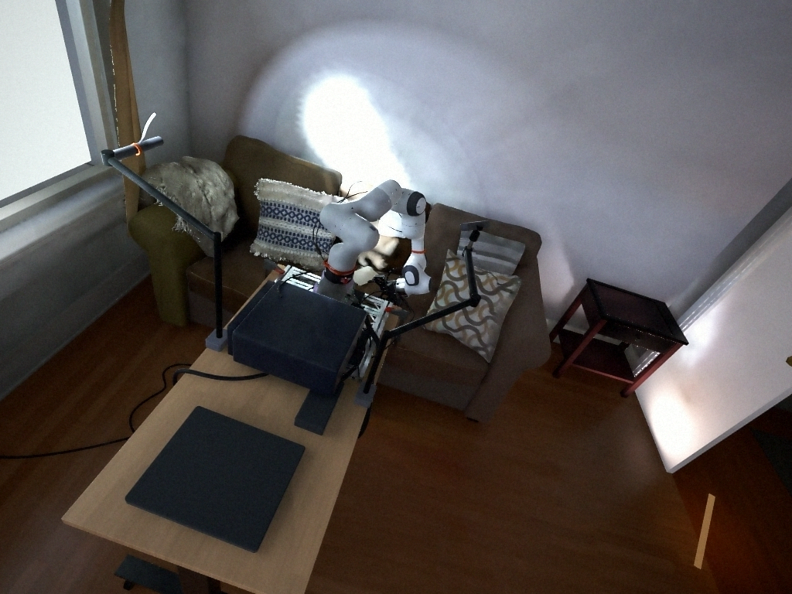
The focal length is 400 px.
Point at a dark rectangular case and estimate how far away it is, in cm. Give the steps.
Location: (294, 326)
Edges: (238, 313), (351, 355)
Span in pixels = sqrt((351 - 238)^2 + (355 - 313)^2) = 121 px
Real span: about 40.3 cm
Depth = focal length * real span / span in pixels = 400 * 40.3 / 121 = 133.2 cm
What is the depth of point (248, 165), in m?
2.354
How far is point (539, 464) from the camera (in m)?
2.296
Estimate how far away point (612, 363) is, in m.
2.908
